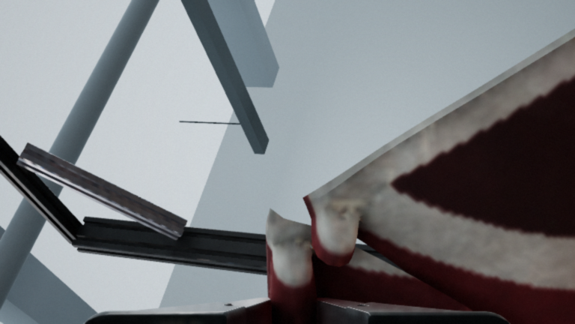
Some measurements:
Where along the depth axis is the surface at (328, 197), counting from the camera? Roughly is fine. 17 cm
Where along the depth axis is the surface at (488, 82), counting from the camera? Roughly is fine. 15 cm
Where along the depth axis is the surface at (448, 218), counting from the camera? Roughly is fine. 17 cm
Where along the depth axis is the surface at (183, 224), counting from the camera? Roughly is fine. 75 cm
